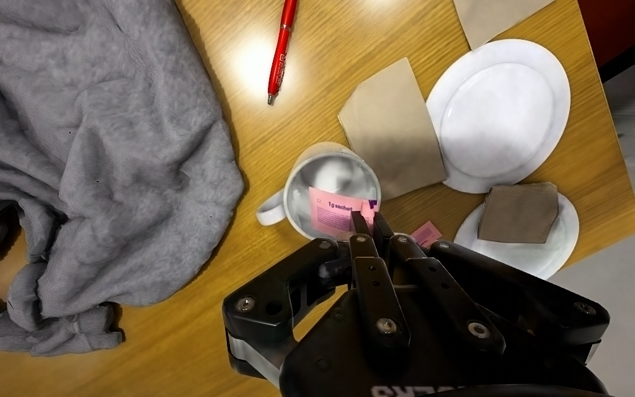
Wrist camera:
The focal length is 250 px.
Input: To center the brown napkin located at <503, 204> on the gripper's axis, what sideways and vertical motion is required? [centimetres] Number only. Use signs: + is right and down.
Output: (23.0, 5.3)
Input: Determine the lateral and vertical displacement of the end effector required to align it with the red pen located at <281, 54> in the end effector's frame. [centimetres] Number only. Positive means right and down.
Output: (-7.4, -13.2)
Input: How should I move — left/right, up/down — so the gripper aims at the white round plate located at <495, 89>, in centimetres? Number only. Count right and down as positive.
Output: (18.1, -9.6)
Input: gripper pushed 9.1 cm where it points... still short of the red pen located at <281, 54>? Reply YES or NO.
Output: YES
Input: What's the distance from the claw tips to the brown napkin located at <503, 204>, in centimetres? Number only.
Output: 29.2
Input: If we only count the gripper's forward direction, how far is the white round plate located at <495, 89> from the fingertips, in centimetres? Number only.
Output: 17.1
